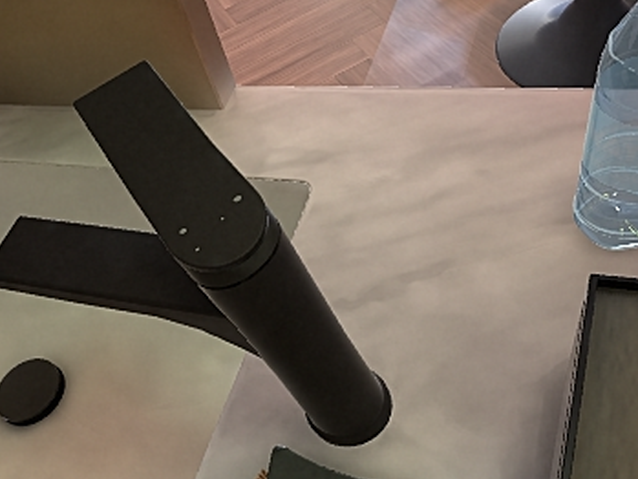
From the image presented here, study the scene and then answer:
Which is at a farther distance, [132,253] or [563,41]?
[563,41]

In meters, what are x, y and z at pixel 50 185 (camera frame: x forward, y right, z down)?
(0.609, -0.257, -0.049)

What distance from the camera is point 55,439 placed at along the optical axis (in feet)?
1.793

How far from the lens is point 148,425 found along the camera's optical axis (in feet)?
1.761

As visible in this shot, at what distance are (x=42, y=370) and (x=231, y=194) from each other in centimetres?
41.4

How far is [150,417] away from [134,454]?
3.5cm

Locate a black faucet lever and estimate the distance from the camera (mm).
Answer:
(134, 139), 285 mm

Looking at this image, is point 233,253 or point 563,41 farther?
point 563,41

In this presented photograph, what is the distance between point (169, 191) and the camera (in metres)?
0.271

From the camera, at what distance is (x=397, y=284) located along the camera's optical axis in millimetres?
417

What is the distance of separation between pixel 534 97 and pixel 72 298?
0.369m

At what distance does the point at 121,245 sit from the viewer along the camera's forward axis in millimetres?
315

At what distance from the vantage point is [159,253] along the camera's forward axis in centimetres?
30.9

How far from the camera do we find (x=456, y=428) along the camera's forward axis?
0.345 meters

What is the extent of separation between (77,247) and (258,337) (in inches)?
4.24

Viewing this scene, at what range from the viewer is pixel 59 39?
0.568m

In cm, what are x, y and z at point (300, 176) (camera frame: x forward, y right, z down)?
(50.3, -1.5, -4.6)

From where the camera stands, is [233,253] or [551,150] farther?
[551,150]
